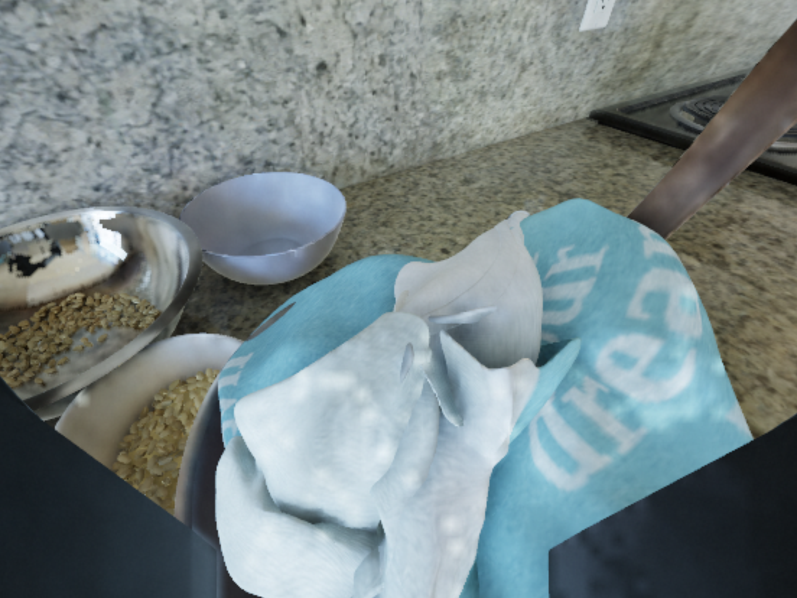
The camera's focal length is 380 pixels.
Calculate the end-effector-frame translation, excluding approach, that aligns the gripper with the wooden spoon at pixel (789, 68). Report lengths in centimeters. 15.3 centimeters to the right, 14.7 centimeters up
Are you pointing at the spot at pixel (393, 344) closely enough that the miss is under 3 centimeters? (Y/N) N
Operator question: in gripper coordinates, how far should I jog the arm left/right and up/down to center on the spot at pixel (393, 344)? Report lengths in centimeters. 0.5 centimeters to the right, 4.9 centimeters up
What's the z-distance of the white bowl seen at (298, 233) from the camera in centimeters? approximately 46.0 centimeters
